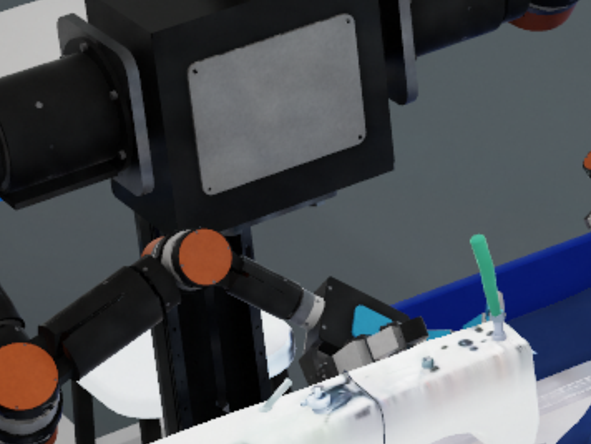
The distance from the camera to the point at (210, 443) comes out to 3.55 meters.
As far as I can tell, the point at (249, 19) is 3.93 meters from the camera.
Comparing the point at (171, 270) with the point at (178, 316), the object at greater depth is the point at (178, 316).
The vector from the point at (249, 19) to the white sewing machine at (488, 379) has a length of 0.57 meters.
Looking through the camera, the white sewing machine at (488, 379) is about 3.64 meters away.
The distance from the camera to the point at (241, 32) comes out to 3.93 meters.
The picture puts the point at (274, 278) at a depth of 3.82 meters.
